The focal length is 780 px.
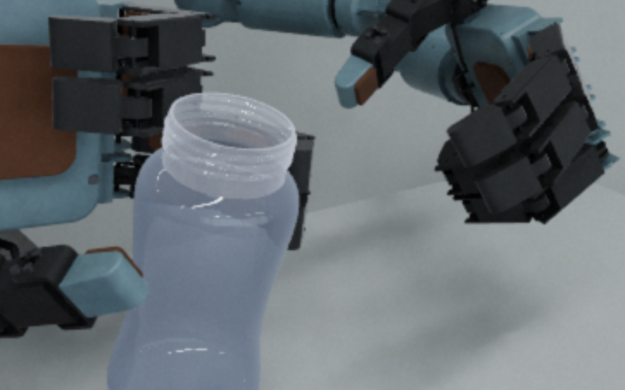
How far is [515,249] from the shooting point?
670 mm

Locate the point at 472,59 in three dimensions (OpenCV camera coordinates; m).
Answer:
(0.105, -0.089, 0.506)

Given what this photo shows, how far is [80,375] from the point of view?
441mm

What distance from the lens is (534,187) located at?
1.199ft

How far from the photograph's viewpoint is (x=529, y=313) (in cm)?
56.8

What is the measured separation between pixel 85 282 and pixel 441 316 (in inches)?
12.28

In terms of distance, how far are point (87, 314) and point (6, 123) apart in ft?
0.306

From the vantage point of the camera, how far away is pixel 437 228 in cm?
69.0

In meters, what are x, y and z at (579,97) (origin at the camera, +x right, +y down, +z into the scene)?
(0.135, -0.049, 0.387)

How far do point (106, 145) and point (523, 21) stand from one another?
24.5cm

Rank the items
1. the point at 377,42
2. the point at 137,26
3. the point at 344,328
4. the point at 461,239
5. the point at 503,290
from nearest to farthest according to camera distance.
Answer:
the point at 137,26
the point at 377,42
the point at 344,328
the point at 503,290
the point at 461,239

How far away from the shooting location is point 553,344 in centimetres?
53.2

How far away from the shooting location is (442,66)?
57.2 centimetres

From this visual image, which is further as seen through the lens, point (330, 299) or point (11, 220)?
point (330, 299)

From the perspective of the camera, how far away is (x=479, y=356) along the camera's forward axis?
1.663ft

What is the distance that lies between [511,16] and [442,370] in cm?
22.2
